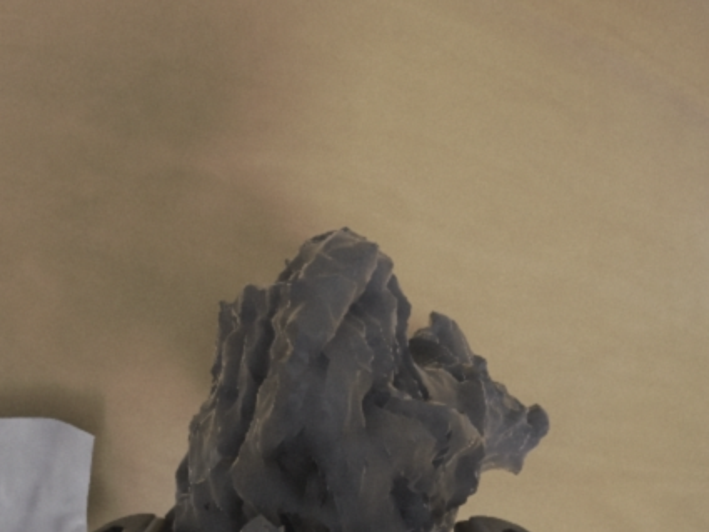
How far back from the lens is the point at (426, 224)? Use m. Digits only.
0.257

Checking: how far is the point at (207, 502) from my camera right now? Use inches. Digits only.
2.9

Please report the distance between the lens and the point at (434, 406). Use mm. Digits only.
81

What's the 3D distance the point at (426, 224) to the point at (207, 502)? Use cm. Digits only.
20.0

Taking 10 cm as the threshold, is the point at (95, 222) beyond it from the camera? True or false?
True.

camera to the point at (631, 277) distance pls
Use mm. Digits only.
284

